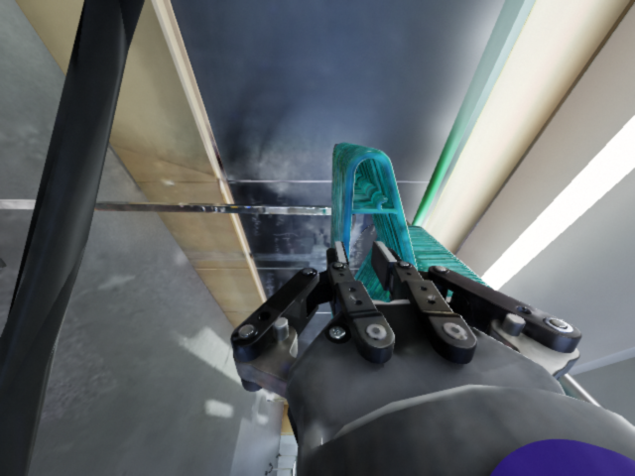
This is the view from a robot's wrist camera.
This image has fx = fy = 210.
In terms of depth, which comes first from the camera: the teal hanger at (389, 177) or the clothes rack at (276, 209)?
=> Of the clothes rack at (276, 209) and the teal hanger at (389, 177), the one nearer the lens is the teal hanger.
Which would the camera see as farther away: pixel (363, 201) or pixel (103, 120)?
=> Of pixel (363, 201) and pixel (103, 120), the one with the larger depth is pixel (363, 201).
Which is the more faraway one, pixel (593, 470) or pixel (551, 326)?
=> Comparing how far pixel (593, 470) and pixel (551, 326) are from the camera, the farther is pixel (551, 326).
Depth to pixel (397, 268), please. I need it in mm.
=> The distance between the lens and pixel (397, 268) is 120 millimeters.
